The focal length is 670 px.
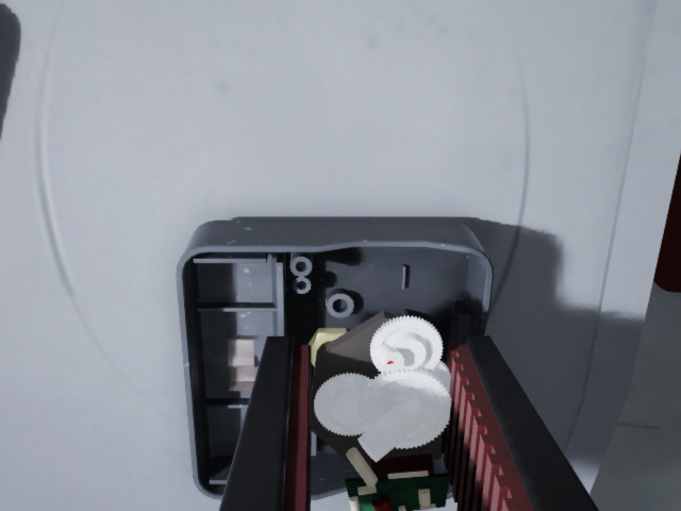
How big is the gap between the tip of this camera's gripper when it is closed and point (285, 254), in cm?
3.4

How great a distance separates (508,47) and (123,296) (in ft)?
0.294

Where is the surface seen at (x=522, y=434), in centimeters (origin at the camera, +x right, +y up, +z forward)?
(2.5, -2.4, 9.1)

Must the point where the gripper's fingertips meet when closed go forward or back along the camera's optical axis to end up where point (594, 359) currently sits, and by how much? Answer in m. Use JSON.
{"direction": "forward", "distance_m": 0.030}

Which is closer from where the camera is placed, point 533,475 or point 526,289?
point 533,475

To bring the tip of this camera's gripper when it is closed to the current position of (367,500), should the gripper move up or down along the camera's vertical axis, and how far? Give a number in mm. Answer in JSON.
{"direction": "down", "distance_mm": 18}

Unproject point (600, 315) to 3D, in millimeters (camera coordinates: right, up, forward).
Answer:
(55, -13, 143)

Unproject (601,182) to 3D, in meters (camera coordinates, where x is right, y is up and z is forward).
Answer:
(0.051, 0.014, 0.133)

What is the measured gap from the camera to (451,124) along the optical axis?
127 mm

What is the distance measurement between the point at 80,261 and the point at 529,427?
92 mm

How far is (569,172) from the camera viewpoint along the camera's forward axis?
5.18 inches

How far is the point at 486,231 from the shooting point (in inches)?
5.33

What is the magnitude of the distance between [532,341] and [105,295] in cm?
9.1

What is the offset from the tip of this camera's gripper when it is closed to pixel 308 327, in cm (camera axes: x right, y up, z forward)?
(-1.3, 1.1, 1.9)

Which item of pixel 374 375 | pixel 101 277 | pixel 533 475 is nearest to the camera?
pixel 533 475

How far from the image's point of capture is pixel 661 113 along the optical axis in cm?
12.7

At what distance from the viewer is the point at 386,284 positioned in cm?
13.3

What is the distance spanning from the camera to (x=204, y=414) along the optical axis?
137 millimetres

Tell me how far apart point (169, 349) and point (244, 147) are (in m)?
0.048

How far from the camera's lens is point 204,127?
0.411 ft

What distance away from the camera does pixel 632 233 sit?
0.448 ft

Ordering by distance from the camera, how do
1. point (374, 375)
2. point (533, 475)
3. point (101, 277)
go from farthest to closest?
point (101, 277)
point (374, 375)
point (533, 475)

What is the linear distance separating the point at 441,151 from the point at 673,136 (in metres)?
0.044

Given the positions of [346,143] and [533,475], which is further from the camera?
[346,143]

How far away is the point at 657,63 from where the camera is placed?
4.85 inches

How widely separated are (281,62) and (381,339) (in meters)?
0.053

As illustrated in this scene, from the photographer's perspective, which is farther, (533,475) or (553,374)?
(553,374)
